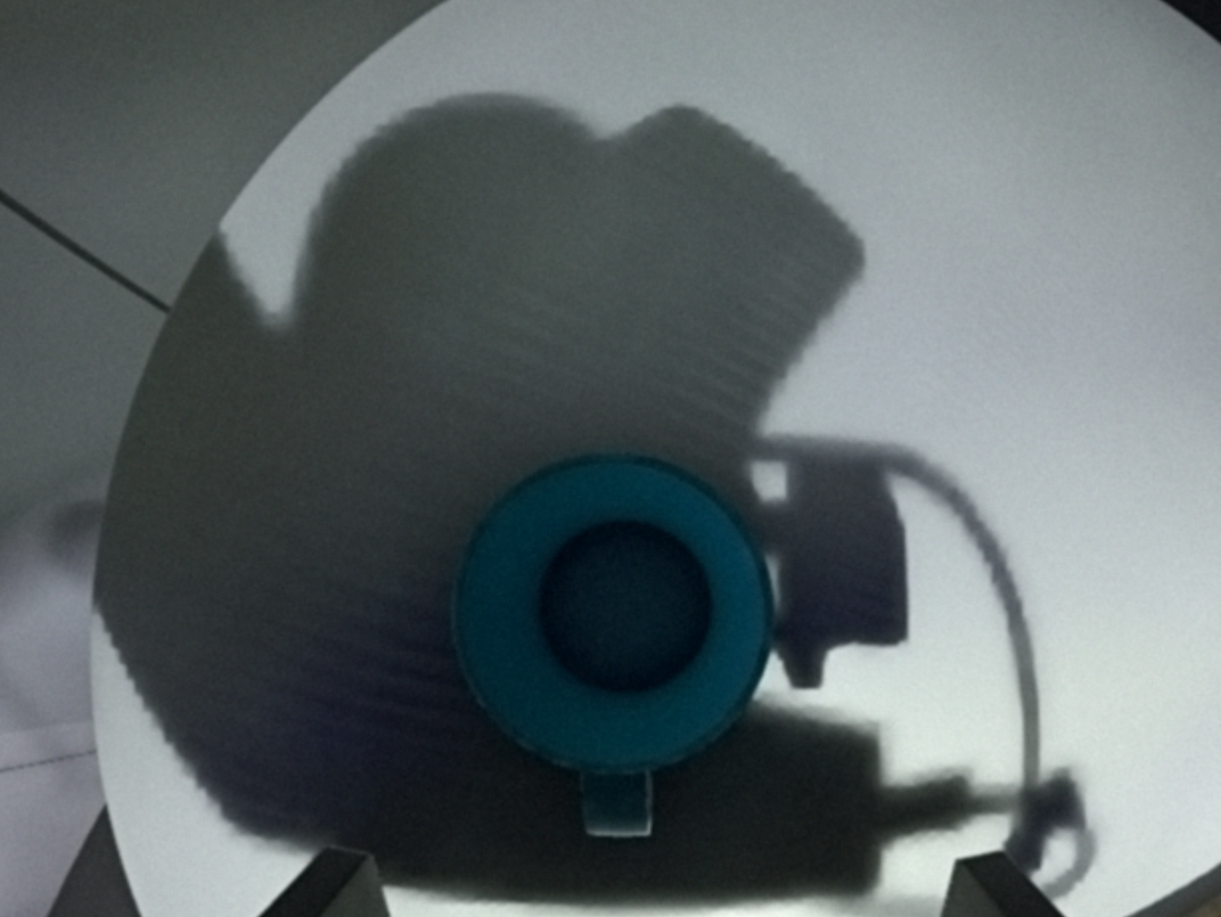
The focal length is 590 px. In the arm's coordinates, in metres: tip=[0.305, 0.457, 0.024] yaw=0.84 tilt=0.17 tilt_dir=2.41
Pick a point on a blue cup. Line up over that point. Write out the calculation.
Blue cup: at (567, 637)
Where the gripper would land: (664, 770)
Offset right in the image ≈ -0.023 m
Offset up in the image ≈ 0.035 m
Image right, in the arm's axes = (cos(yaw), sin(yaw)) = (cos(0.84), sin(0.84)) = (0.667, 0.745)
Image up, in the arm's axes = (-sin(yaw), cos(yaw)) = (-0.745, 0.667)
Move = offset right · image right + offset up · image up = -0.023 · (0.667, 0.745) + 0.035 · (-0.745, 0.667) = (-0.041, 0.006) m
Goal = tip + move = (0.305, 0.457) + (-0.041, 0.006) = (0.264, 0.463) m
Length of the move = √((-0.041)² + 0.006²) = 0.041 m
Already lined up (within 0.02 m)? 0.041 ≥ 0.02, so no
